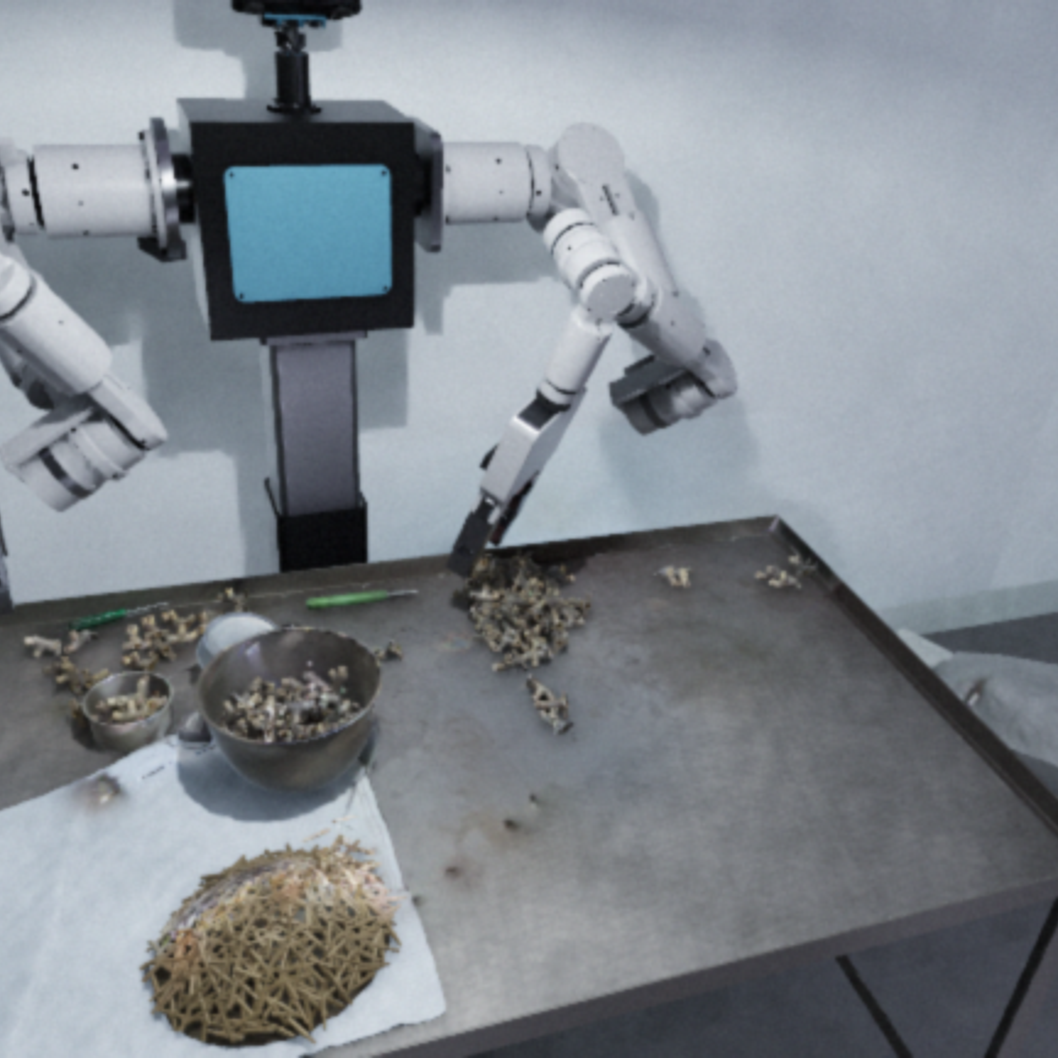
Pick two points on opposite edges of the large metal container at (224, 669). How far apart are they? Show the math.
Real span ≈ 19.9 cm
Opposite edges: (215, 746), (380, 663)
Apparent span = sqrt((380 - 215)^2 + (746 - 663)^2) = 185 px
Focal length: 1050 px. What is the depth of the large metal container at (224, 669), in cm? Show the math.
Depth = focal length * real span / apparent span = 1050 * 19.9 / 185 = 112.9 cm
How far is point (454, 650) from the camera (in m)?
1.43
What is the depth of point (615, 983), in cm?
100.1
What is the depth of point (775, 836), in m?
1.18
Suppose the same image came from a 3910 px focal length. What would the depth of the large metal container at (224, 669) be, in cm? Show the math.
Depth = focal length * real span / apparent span = 3910 * 19.9 / 185 = 420.6 cm
